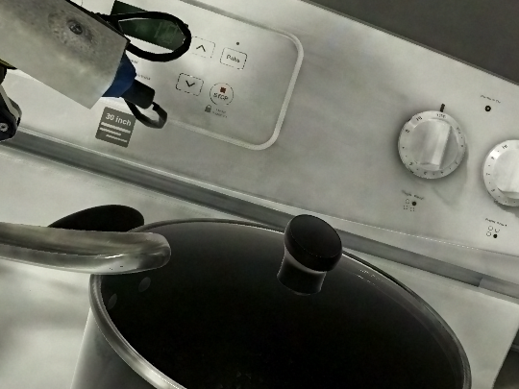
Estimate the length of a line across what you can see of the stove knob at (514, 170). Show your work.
Actual size: about 5.4 cm
Opposite edges: (514, 140), (514, 206)
Apparent size = 206 - 140 = 66 px
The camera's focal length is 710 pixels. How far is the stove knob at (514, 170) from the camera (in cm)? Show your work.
Depth = focal length * actual size / apparent size = 710 * 5.4 / 66 = 58.1 cm
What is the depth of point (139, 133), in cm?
53.7
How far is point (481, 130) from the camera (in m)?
0.574
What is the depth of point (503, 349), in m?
0.636
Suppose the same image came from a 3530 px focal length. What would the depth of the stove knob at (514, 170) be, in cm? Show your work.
Depth = focal length * actual size / apparent size = 3530 * 5.4 / 66 = 288.8 cm
